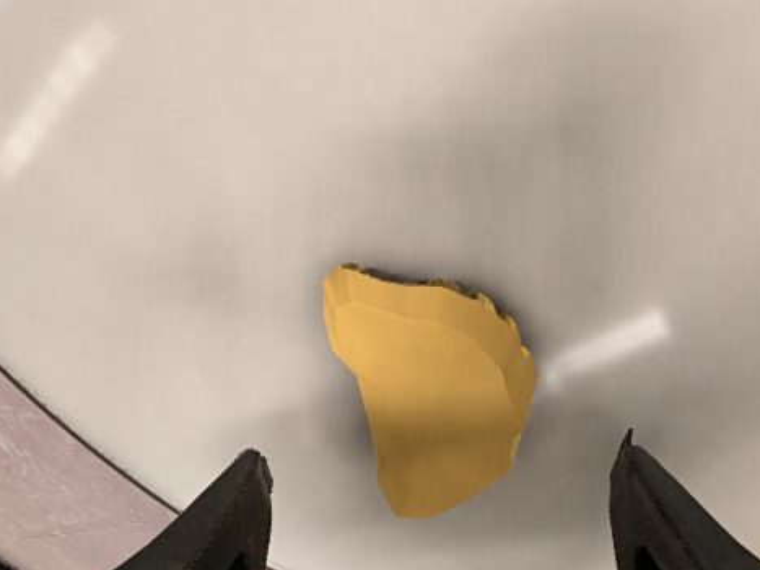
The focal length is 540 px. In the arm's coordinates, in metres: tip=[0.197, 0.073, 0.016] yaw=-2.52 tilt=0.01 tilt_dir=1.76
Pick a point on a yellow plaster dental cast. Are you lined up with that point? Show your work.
Yellow plaster dental cast: at (404, 347)
Where the gripper would land: (442, 441)
Error right in the picture ~ -0.008 m
Error up in the picture ~ 0.022 m
Picture right, in the arm's axes = (cos(yaw), sin(yaw)) = (cos(-2.52), sin(-2.52)) = (-0.813, -0.582)
Picture up, in the arm's axes = (-sin(yaw), cos(yaw)) = (0.582, -0.813)
Move = error right * picture right + error up * picture up = -0.008 * (-0.813, -0.582) + 0.022 * (0.582, -0.813) = (0.019, -0.013) m
Goal = tip + move = (0.197, 0.073) + (0.019, -0.013) = (0.216, 0.060) m
Distance to move = sqrt(0.019**2 + (-0.013)**2) = 0.023 m
Lined up (within 0.02 m)? 0.023 >= 0.02, so no
